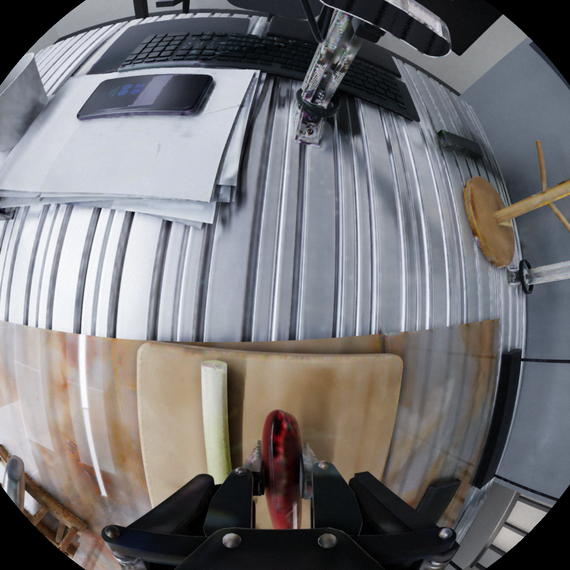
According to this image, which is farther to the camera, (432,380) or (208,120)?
(432,380)

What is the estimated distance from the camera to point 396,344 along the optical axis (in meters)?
0.22

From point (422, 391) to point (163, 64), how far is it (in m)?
0.52

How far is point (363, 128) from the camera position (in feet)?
0.88

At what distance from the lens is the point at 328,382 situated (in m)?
0.18

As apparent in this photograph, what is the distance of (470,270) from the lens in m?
0.27

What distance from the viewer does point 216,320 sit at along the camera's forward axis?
189mm

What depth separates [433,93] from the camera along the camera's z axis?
0.34 meters

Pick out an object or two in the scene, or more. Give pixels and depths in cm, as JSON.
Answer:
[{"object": "black keyboard", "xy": [165, 54], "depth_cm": 18.8}, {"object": "scallion", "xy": [213, 388], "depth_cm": 14.2}, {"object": "black smartphone", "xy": [147, 94], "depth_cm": 17.8}, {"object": "wooden mug tree", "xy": [499, 250], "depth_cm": 27.0}, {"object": "red pepper", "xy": [279, 482], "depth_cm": 10.2}, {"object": "long black bar", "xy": [502, 430], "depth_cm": 23.8}]

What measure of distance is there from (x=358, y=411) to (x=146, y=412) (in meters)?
0.18

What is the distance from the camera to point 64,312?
0.510 feet

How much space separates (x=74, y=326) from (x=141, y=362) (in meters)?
0.09

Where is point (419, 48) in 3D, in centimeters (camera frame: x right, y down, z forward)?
(8.8, -15.5, 8.3)

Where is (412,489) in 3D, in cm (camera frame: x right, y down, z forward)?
(17.2, 27.5, 20.6)

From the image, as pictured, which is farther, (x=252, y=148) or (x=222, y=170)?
(x=252, y=148)

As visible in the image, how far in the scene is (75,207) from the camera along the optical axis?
16.7 centimetres

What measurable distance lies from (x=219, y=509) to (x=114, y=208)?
23.6 centimetres
